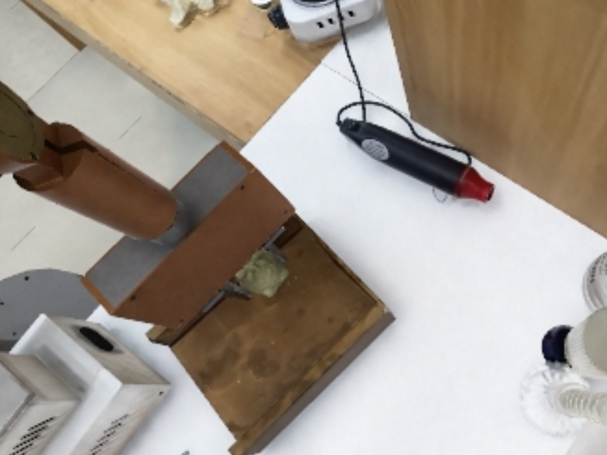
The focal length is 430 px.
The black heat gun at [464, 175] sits 19 inches from the camera.
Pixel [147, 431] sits 23 inches from the camera.
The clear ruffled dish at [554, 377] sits 16 inches from the camera.
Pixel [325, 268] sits 21 inches from the camera.
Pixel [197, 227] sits 14 inches from the camera.
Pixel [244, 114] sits 29 inches from the camera.
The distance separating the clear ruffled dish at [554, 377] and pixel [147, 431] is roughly 20 inches.
